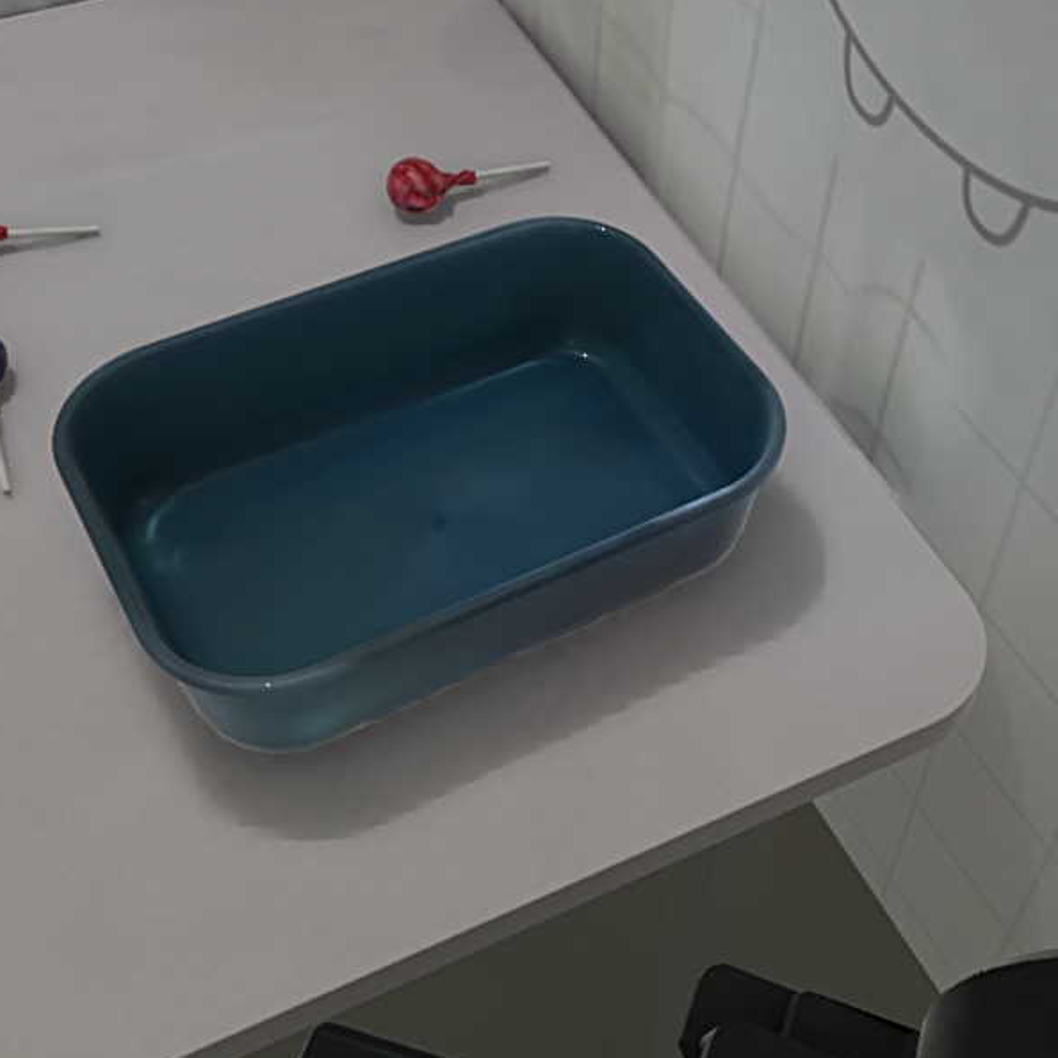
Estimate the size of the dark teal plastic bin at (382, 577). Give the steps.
Real size: about 24.5 cm
Edges: (117, 597), (719, 324)
Size in the image = sqrt((719 - 117)^2 + (597 - 324)^2) = 661 px
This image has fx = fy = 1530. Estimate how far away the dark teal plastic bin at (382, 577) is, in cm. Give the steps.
Distance from the camera = focal length * real size / size in the image = 1530 * 24.5 / 661 = 56.7 cm
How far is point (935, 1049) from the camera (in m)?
0.180
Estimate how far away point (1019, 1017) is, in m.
0.169
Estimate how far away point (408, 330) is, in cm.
62.8
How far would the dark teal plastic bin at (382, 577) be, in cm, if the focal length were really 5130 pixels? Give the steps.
Distance from the camera = focal length * real size / size in the image = 5130 * 24.5 / 661 = 190.1 cm
